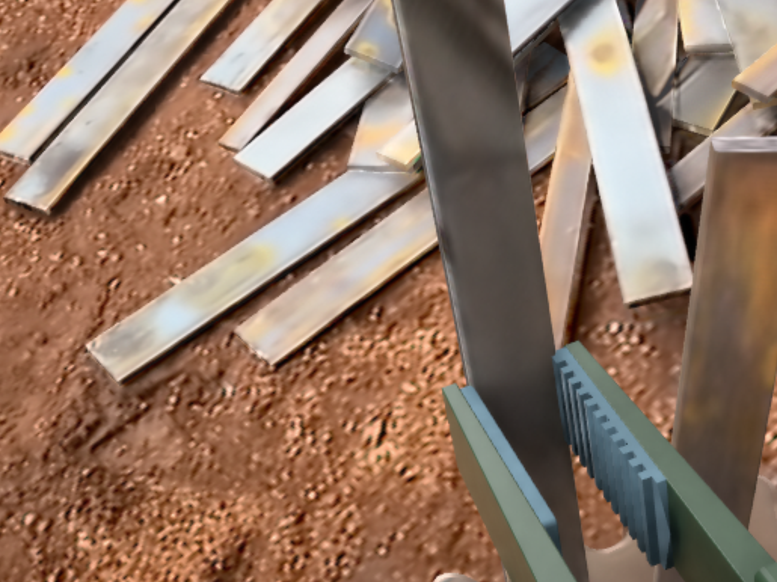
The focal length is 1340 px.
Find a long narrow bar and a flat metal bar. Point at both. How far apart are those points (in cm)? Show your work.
Long narrow bar: at (468, 77), depth ≈ 25.0 cm
Flat metal bar: at (717, 341), depth ≈ 30.7 cm
Offset across the image ≈ 8.2 cm
Depth offset = 30.7 - 25.0 = 5.7 cm
Straight-line distance = sqrt(offset across the image^2 + depth offset^2) = sqrt(8.2^2 + 5.7^2) = 10.0 cm
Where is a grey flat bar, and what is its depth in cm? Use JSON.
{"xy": [82, 134], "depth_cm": 76.1}
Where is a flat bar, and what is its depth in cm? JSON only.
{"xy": [527, 2], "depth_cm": 72.8}
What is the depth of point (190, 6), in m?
0.82
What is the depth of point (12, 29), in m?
0.84
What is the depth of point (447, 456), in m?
0.59
